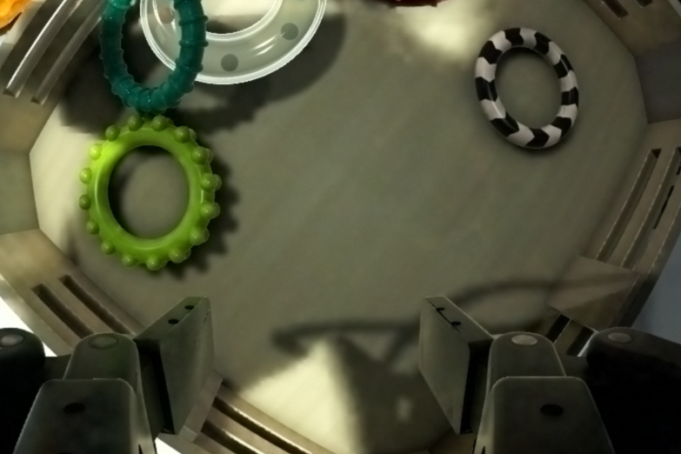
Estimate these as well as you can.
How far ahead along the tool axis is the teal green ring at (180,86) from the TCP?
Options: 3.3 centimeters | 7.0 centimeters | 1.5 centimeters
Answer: 3.3 centimeters
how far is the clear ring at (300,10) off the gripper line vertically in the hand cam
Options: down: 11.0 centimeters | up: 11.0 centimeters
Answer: up: 11.0 centimeters
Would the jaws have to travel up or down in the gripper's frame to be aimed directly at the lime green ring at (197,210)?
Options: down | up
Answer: up
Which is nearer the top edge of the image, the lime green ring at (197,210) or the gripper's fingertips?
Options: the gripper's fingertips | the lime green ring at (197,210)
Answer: the lime green ring at (197,210)
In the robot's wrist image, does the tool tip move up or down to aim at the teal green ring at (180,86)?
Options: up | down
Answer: up
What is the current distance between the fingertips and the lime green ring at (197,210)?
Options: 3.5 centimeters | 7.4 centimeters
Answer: 7.4 centimeters
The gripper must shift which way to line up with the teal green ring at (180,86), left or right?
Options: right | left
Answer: left
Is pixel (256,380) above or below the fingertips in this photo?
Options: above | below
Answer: below
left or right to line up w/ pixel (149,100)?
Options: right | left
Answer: left
